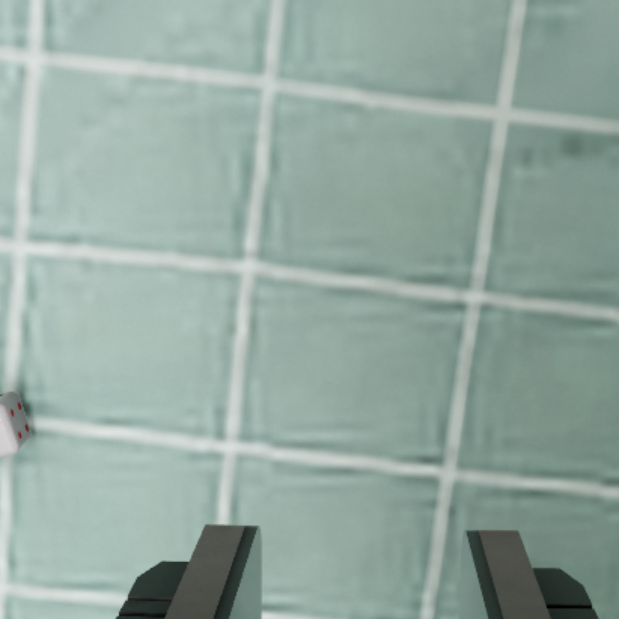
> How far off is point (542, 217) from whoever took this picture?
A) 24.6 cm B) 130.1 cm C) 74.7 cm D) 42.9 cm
A)
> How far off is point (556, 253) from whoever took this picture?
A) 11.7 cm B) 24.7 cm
B)
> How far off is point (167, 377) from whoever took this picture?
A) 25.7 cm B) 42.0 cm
A)
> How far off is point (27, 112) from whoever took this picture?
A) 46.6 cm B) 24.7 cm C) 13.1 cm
B)
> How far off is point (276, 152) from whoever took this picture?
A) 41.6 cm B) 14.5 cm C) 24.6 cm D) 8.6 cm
C)
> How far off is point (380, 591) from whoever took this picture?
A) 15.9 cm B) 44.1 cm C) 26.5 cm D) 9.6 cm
C)
